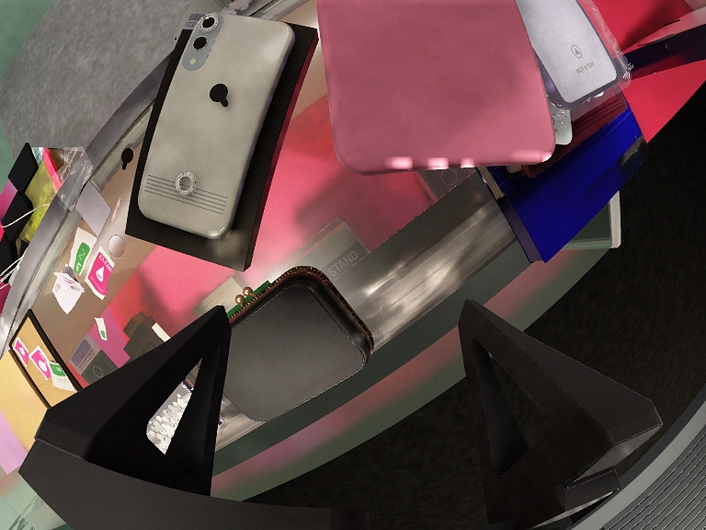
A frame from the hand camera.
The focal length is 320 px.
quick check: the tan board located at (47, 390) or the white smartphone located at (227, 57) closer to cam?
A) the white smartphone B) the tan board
A
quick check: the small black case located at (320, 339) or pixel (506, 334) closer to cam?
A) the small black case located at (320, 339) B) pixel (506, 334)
B
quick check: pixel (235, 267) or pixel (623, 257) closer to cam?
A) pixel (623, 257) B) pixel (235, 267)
B
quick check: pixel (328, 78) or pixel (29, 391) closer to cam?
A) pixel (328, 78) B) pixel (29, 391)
A
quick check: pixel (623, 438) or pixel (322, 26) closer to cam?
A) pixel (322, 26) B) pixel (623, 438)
B
